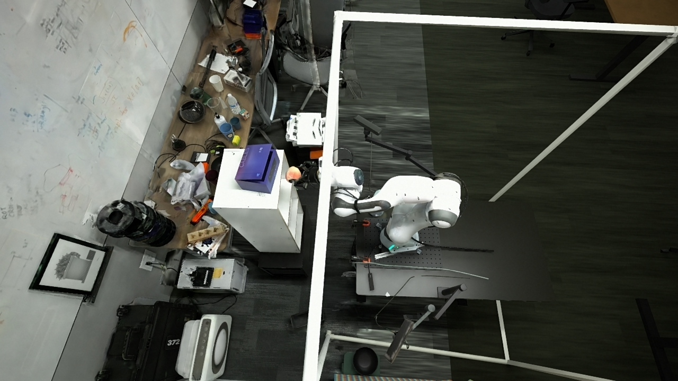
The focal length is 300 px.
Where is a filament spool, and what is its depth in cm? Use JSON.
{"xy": [103, 220], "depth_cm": 159.6}
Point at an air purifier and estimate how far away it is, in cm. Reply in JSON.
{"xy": [206, 334], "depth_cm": 196.6}
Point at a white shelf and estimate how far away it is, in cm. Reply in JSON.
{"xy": [256, 224], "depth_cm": 156.9}
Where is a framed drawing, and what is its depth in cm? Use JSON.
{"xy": [58, 269], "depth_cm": 146.4}
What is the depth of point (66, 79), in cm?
147.5
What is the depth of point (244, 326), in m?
2.41
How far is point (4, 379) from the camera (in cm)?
127.0
